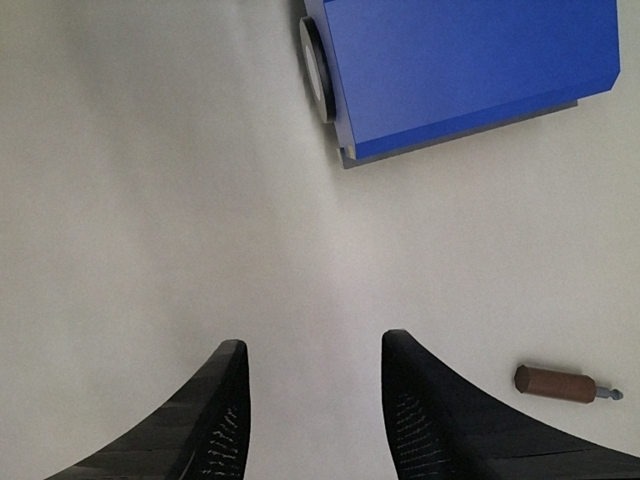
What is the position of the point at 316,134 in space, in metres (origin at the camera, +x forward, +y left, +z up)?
(0.228, 0.002, 0.049)

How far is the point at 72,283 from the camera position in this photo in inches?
9.14

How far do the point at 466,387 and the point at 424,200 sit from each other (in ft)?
0.523

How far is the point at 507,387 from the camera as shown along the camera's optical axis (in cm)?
26.7

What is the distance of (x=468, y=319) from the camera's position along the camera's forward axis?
0.840 ft

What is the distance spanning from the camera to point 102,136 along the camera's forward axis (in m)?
0.219

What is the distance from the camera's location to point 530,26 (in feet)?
0.546

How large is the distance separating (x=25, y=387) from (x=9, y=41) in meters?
0.163

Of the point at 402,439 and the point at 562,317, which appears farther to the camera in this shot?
the point at 562,317

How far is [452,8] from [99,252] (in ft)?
0.601

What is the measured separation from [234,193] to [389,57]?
0.100m

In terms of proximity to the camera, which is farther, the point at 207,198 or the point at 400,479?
the point at 207,198

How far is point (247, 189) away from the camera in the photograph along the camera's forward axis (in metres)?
0.231

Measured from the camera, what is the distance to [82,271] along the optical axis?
0.231 meters

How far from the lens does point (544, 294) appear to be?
0.844ft

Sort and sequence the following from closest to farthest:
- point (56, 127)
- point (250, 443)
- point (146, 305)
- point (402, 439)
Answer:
point (402, 439)
point (56, 127)
point (146, 305)
point (250, 443)

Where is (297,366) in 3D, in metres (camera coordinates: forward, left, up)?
(0.252, 0.011, -0.065)
